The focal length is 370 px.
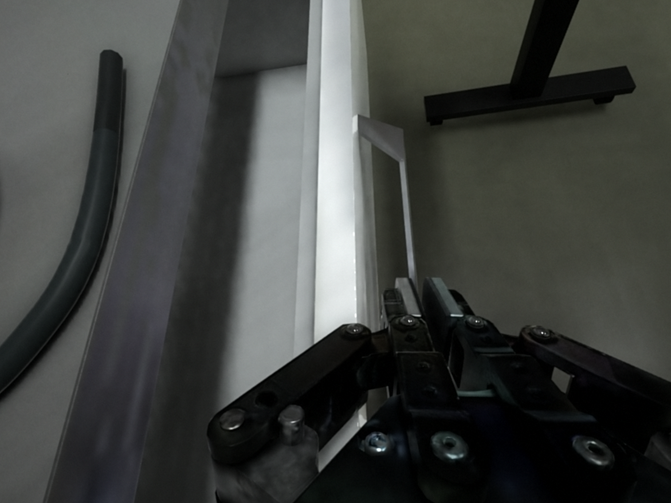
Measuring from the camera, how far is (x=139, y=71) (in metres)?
0.163

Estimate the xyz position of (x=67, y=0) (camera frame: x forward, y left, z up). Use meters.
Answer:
(0.199, 0.143, 0.133)

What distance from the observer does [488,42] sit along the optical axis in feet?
4.570

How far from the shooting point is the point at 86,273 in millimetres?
117

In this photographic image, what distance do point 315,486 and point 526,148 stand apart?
131.1 centimetres

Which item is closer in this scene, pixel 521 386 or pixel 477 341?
pixel 521 386

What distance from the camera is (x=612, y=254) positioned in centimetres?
99.5

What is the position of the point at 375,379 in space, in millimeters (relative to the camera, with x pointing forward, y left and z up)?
(119, -13, -41)

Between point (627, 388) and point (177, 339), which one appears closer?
point (627, 388)

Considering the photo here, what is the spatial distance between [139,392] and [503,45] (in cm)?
162.7

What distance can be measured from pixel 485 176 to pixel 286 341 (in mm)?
1041

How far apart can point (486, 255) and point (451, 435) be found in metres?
1.064

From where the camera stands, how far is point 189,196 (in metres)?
0.177

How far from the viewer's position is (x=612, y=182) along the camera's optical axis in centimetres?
108.1

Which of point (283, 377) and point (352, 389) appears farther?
point (352, 389)

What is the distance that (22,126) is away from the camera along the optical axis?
0.527ft

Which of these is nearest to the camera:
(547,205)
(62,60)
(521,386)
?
(521,386)

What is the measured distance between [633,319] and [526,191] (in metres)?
0.430

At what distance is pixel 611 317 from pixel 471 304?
1.087 feet

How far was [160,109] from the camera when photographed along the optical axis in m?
0.159

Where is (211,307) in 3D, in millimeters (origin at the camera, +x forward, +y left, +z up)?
(323, 108, -49)

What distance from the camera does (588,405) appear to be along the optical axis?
10.2 centimetres

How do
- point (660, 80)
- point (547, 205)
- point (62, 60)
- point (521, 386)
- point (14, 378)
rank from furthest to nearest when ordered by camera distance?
point (660, 80)
point (547, 205)
point (62, 60)
point (14, 378)
point (521, 386)
